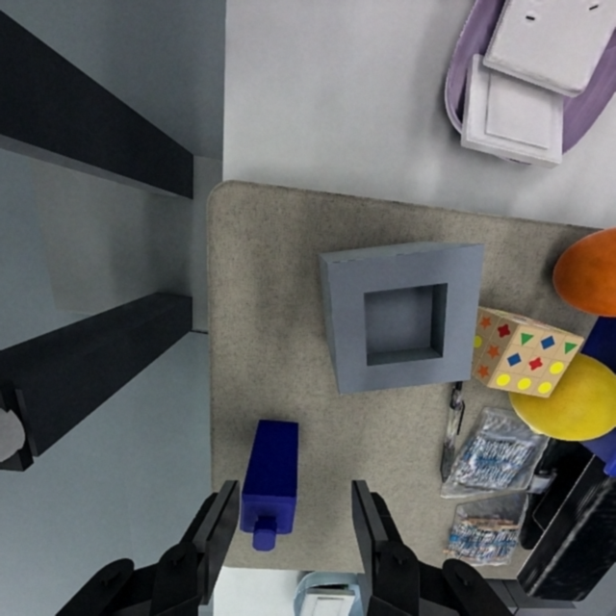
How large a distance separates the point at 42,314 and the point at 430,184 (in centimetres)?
148.6

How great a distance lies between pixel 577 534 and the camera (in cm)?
24.3

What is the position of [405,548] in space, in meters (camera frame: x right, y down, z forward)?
(0.035, 0.086, 0.082)

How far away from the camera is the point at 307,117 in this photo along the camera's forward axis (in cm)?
21.5

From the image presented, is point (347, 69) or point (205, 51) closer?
point (347, 69)

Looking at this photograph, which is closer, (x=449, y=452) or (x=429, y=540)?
(x=449, y=452)

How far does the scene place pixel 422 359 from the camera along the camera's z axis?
148 mm

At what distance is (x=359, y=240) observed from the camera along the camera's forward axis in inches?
7.83

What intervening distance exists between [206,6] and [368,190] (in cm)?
101.3

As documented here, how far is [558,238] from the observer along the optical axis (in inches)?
7.96

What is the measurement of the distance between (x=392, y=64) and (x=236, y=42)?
0.138 m

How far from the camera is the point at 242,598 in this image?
0.443 m

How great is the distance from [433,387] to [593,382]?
0.375 feet

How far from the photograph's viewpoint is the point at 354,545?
0.321 meters

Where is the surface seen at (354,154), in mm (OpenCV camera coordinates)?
(46, -151, 225)

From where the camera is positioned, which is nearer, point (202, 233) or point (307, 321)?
point (307, 321)

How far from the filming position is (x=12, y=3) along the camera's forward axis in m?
0.696
